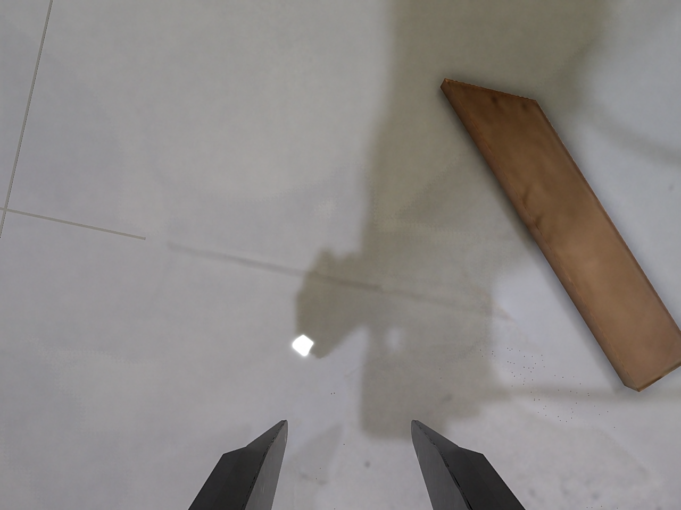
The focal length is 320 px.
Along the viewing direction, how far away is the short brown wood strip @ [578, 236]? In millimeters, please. 162 mm
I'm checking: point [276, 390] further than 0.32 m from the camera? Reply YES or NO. NO
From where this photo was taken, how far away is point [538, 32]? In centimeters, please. 17.3 cm
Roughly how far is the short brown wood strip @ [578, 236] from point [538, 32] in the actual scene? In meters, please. 0.112 m
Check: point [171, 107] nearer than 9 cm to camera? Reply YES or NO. NO
